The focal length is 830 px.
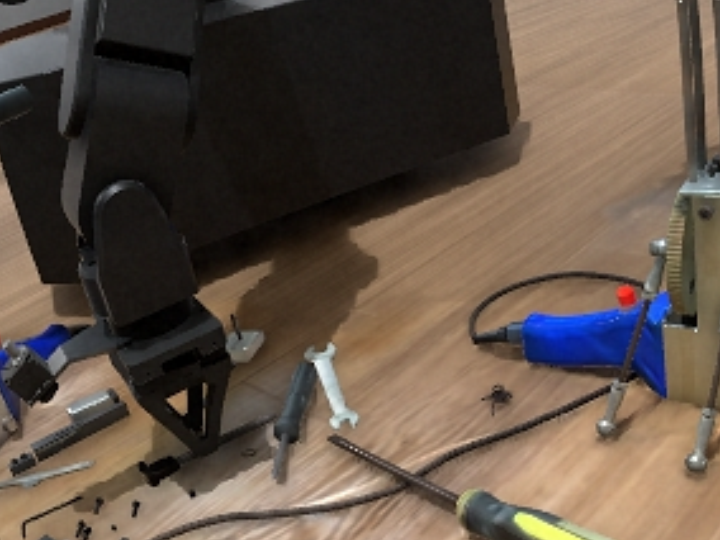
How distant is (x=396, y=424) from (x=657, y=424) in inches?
6.91

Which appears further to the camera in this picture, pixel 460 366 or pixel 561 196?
pixel 561 196

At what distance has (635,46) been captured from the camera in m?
1.427

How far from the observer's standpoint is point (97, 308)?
499 millimetres

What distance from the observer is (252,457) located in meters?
0.566

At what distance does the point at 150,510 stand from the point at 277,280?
331 mm

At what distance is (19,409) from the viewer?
0.668 metres

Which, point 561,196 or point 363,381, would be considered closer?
point 363,381

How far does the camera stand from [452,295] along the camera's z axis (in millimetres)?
715

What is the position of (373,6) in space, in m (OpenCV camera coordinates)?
(0.010, -0.269, 0.826)

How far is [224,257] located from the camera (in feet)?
2.971

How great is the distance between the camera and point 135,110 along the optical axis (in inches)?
18.20

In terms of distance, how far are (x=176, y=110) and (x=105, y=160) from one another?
51 mm

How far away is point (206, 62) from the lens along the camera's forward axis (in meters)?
0.771

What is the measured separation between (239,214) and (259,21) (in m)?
0.191

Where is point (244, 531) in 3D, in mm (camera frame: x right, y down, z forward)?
(-75, 160, 497)
